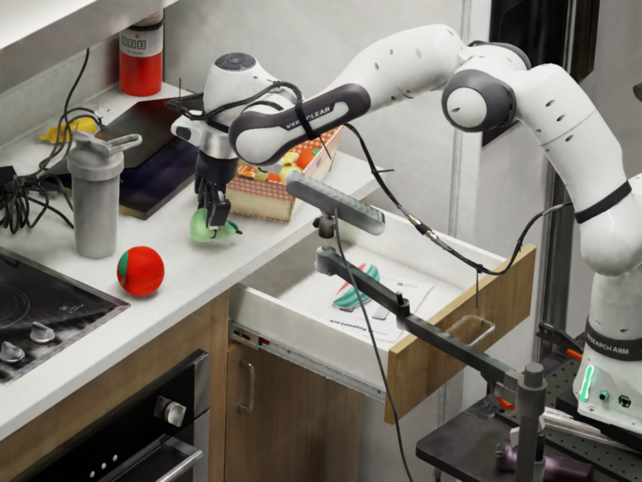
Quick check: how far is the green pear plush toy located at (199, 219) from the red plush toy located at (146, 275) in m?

0.20

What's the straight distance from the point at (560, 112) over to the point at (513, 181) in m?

0.83

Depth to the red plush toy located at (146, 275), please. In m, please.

4.31

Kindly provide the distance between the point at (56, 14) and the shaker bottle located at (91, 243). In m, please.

0.68

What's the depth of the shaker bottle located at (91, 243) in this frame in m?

4.44

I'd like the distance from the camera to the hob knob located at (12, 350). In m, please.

4.17

